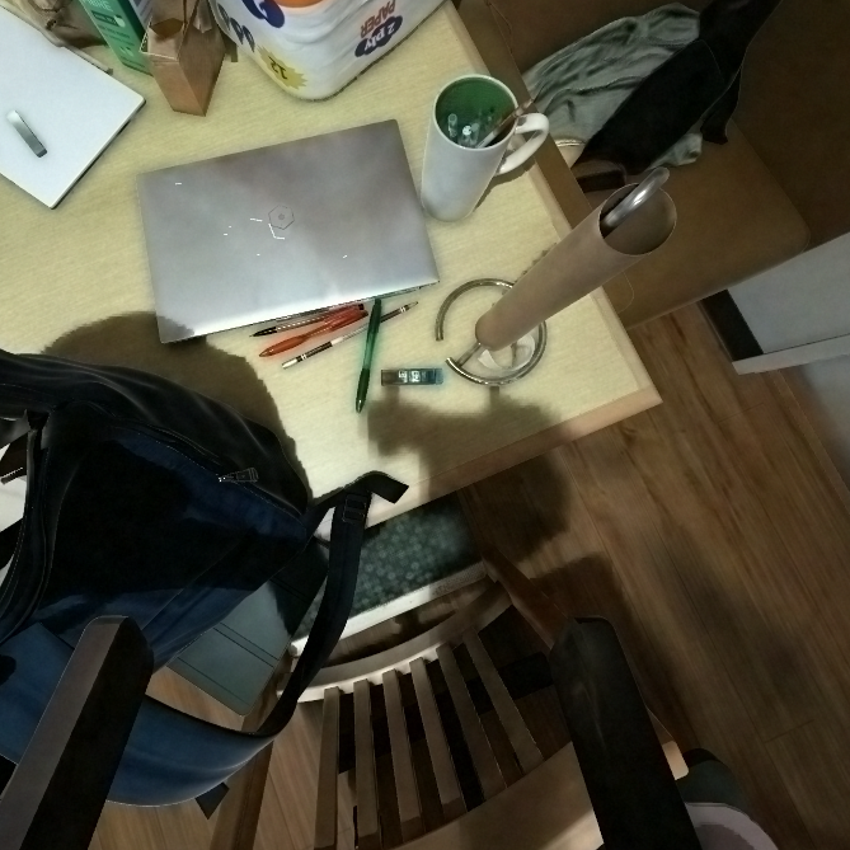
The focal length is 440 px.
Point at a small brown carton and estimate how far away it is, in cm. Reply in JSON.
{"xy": [174, 65], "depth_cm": 52.1}
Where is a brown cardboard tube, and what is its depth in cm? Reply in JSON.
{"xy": [583, 254], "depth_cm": 27.7}
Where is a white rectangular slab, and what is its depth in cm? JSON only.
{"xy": [28, 122], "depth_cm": 59.3}
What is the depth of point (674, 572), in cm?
121.3
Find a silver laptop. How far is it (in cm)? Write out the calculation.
Location: (360, 214)
Endpoints: (147, 259), (419, 201)
Size in the image = √((419 − 147)² + (259 − 201)²) = 278 px
Physical size ≈ 34.5 cm
Depth = focal length × physical size ÷ size in the image = 440 × 34.5 ÷ 278 = 54.6 cm
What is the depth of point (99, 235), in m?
0.575
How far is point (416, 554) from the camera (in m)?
0.791
